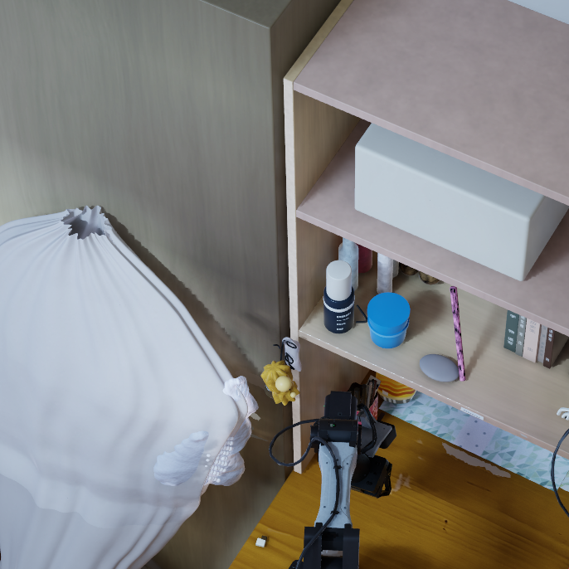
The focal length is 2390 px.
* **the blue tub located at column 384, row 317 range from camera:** 4.00 m
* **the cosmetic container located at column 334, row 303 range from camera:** 4.00 m
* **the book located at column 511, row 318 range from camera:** 3.97 m
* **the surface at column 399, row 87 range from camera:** 3.54 m
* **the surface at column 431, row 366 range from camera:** 4.01 m
